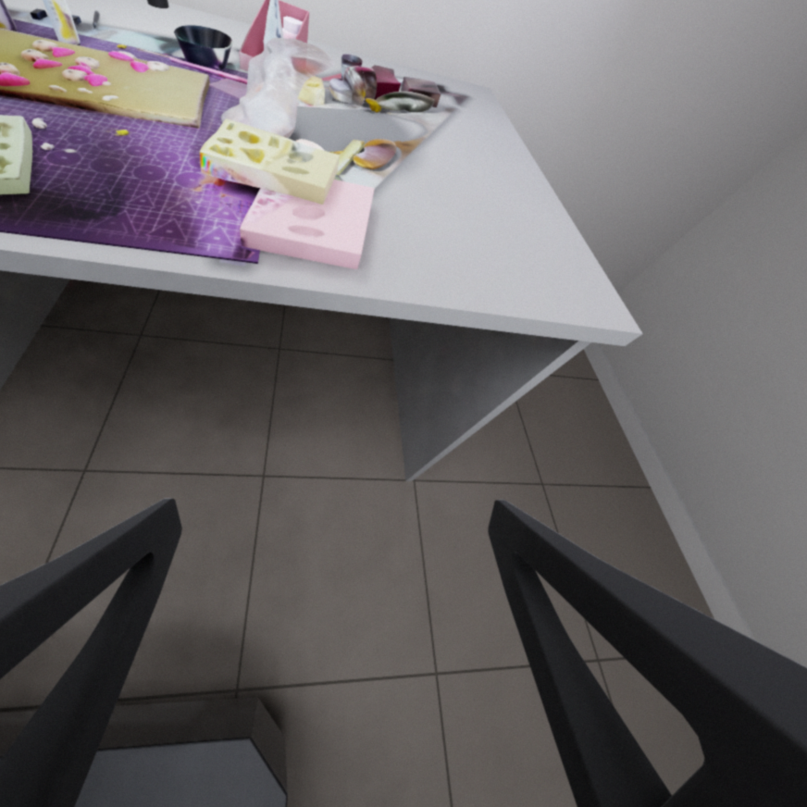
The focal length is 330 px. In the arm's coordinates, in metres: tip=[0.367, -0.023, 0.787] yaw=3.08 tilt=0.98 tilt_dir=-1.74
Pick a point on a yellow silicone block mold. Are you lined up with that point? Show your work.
Yellow silicone block mold: at (275, 155)
Spot straight below the gripper: (286, 574)
Error right in the image ~ -0.064 m
Error up in the image ~ 0.362 m
Image right, in the arm's axes = (cos(yaw), sin(yaw)) = (cos(3.08), sin(3.08)) = (-0.998, 0.062)
Image up, in the arm's axes = (-sin(yaw), cos(yaw)) = (-0.062, -0.998)
Move = error right * image right + error up * image up = -0.064 * (-0.998, 0.062) + 0.362 * (-0.062, -0.998) = (0.041, -0.365) m
Target = tip + move = (0.367, -0.023) + (0.041, -0.365) = (0.408, -0.388) m
Length of the move = sqrt(0.041**2 + (-0.365)**2) = 0.367 m
Lined up (within 0.02 m)? 0.367 >= 0.02, so no
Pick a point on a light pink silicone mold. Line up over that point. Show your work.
Light pink silicone mold: at (340, 232)
Spot straight below the gripper: (286, 574)
Error right in the image ~ 0.009 m
Error up in the image ~ 0.280 m
Image right, in the arm's axes = (cos(yaw), sin(yaw)) = (cos(3.08), sin(3.08)) = (-0.998, 0.062)
Image up, in the arm's axes = (-sin(yaw), cos(yaw)) = (-0.062, -0.998)
Move = error right * image right + error up * image up = 0.009 * (-0.998, 0.062) + 0.280 * (-0.062, -0.998) = (-0.026, -0.279) m
Target = tip + move = (0.367, -0.023) + (-0.026, -0.279) = (0.341, -0.302) m
Length of the move = sqrt((-0.026)**2 + (-0.279)**2) = 0.280 m
Lined up before moving (within 0.02 m)? 0.280 >= 0.02, so no
